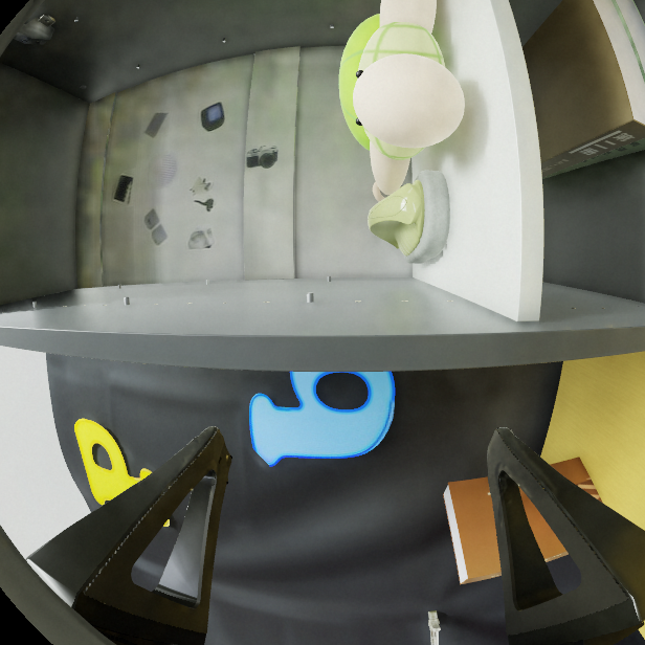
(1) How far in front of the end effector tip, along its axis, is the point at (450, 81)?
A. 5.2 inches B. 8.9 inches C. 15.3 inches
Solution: A
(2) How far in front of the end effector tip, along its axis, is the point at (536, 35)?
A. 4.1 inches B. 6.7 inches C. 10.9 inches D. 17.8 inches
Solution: C
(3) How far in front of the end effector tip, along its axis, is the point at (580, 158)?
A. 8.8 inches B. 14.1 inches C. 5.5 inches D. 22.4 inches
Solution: A
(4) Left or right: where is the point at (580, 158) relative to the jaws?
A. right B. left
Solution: A
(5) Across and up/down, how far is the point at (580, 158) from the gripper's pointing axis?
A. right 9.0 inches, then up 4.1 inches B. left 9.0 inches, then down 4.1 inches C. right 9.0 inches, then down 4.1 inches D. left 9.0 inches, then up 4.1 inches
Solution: A
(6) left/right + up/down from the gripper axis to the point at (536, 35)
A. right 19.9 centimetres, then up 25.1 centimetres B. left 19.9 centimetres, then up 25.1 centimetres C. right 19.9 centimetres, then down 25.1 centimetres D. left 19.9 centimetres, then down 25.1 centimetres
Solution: A
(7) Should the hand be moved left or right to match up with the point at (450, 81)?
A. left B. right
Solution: B
